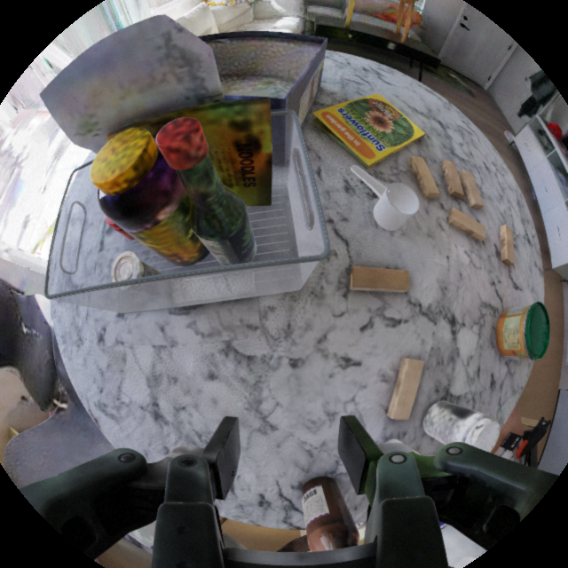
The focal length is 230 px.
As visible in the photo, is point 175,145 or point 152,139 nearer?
point 175,145

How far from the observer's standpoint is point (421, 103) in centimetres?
36.1

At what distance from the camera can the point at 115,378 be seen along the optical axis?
23.4 cm

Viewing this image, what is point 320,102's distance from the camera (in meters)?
0.339

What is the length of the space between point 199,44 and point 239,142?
94 millimetres

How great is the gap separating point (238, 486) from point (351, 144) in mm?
506

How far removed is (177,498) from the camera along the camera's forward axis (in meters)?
0.033

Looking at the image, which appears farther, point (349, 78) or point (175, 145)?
point (349, 78)

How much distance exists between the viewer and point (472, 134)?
35.0 centimetres

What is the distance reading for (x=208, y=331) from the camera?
252 mm

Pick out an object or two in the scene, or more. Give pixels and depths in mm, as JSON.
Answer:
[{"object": "white scoop", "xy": [400, 195], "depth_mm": 264}, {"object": "bottle", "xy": [222, 214], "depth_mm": 157}, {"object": "yellow book", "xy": [367, 143], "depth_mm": 303}]

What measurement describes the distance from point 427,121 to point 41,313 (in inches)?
51.15

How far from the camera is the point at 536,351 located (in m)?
0.181

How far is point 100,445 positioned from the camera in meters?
0.393

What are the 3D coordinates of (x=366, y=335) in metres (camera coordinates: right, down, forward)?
(0.095, 0.060, 0.253)

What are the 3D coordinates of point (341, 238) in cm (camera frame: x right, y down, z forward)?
(7.1, -5.7, 27.8)

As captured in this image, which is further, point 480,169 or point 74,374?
point 480,169

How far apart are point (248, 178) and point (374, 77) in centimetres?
49.7
